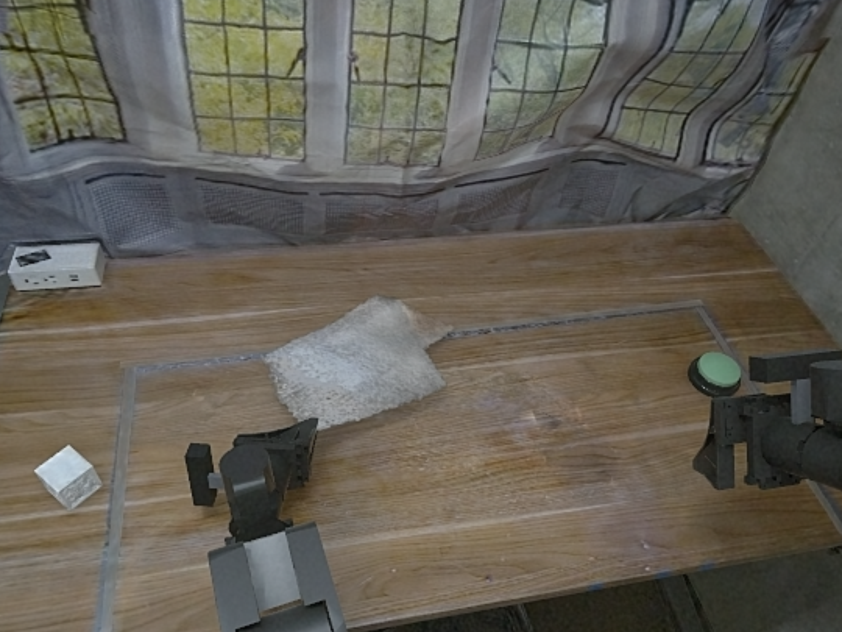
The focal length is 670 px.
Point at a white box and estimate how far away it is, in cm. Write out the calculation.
Pixel: (53, 275)
Edge pixels: (55, 245), (58, 290)
Span in the image = sqrt((58 - 55)**2 + (290 - 245)**2) = 45 px
Actual span ~ 8.1 cm
Distance from the camera = focal length * actual span / span in the image = 670 * 8.1 / 45 = 120.6 cm
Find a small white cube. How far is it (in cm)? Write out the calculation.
Pixel: (61, 484)
Edge pixels: (53, 456), (85, 498)
Span in the image = sqrt((85 - 53)**2 + (498 - 456)**2) = 53 px
Actual span ~ 7.1 cm
Distance from the camera = focal length * actual span / span in the image = 670 * 7.1 / 53 = 89.8 cm
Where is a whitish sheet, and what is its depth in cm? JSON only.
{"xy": [350, 353], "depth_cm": 106.0}
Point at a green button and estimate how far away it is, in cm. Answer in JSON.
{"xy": [718, 372], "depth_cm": 112.3}
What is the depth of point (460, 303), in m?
1.237
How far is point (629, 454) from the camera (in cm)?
104.7
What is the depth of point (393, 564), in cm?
90.0
